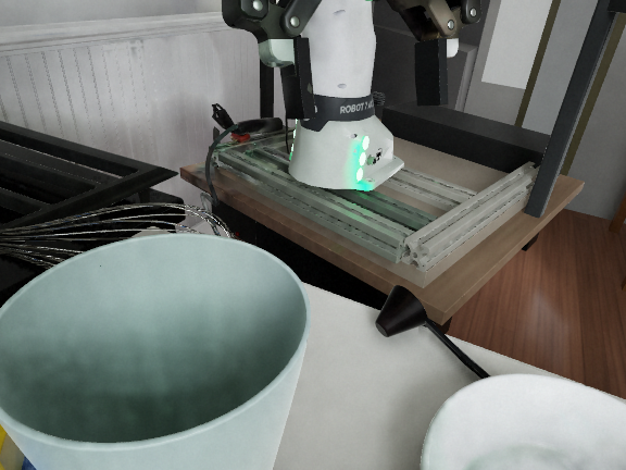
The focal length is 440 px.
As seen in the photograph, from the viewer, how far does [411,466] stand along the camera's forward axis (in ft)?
0.747

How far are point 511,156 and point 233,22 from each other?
34.96 inches

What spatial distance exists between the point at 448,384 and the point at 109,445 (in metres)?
0.227

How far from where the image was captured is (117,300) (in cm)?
17.0

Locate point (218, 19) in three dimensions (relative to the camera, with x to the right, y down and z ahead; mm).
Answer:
(-339, -787, 1623)

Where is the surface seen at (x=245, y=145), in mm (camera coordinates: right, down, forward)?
(-135, -181, 893)

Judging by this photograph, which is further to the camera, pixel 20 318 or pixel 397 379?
pixel 397 379

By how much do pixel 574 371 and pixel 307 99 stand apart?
1.673m

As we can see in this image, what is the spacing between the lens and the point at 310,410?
255 mm

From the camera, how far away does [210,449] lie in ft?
0.350

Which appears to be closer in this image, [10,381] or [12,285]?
[10,381]

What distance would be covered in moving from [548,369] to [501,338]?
0.187 meters

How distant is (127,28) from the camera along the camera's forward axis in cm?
130.9

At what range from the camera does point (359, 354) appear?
0.294 metres

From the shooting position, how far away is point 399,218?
2.207 ft

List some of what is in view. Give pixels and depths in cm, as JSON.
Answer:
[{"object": "grate", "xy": [133, 171], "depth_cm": 44.6}, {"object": "black scoop", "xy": [399, 305], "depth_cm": 30.0}, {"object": "cup", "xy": [125, 349], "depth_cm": 17.8}]

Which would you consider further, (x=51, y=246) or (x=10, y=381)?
(x=51, y=246)

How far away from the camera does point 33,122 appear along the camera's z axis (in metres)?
1.174
